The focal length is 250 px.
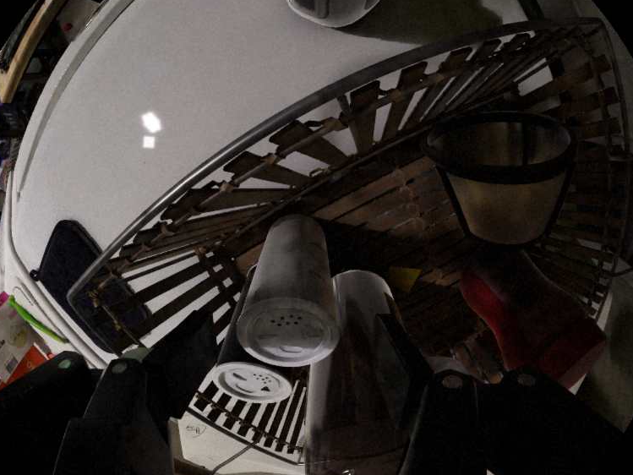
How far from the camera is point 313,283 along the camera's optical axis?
9.9 cm

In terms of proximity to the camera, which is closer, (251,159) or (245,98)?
(251,159)

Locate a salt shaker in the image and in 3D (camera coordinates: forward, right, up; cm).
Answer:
(295, 258), at (11.2, -0.9, -0.9)

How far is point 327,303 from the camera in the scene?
0.096 m

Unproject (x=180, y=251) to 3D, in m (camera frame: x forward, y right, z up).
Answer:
(0.132, -0.079, -0.008)

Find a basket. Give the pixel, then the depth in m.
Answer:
(319, 148), 0.094 m

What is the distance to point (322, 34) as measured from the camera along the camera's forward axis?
12.6 centimetres

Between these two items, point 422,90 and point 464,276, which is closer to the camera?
point 422,90

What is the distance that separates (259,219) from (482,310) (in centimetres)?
17.5

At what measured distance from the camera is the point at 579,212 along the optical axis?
0.362ft

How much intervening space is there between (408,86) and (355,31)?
10.4 cm

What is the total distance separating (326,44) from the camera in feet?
0.424

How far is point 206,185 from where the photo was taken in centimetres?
7.9

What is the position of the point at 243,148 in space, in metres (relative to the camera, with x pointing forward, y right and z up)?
(0.064, -0.020, 0.024)

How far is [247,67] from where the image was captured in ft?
0.442

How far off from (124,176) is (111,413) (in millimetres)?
198

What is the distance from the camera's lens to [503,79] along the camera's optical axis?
92mm

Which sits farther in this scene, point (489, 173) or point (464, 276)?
point (464, 276)

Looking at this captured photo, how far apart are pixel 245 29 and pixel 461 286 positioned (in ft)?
0.830

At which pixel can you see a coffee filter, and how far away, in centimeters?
(476,152), 14.3 centimeters
